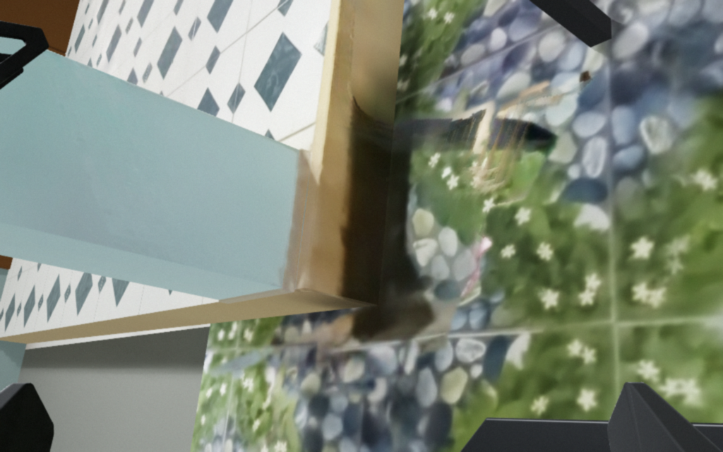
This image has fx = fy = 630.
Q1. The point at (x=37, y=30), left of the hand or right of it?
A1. My answer: left.

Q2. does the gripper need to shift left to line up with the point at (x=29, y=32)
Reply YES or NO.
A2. YES

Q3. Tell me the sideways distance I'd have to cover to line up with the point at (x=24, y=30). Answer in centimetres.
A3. About 23.3 centimetres to the left.

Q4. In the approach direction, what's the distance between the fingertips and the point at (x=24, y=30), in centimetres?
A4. 36.9 centimetres more.

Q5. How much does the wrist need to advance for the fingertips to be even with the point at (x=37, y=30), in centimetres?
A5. Roughly 37.6 centimetres.

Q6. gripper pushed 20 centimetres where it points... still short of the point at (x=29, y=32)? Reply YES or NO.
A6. YES

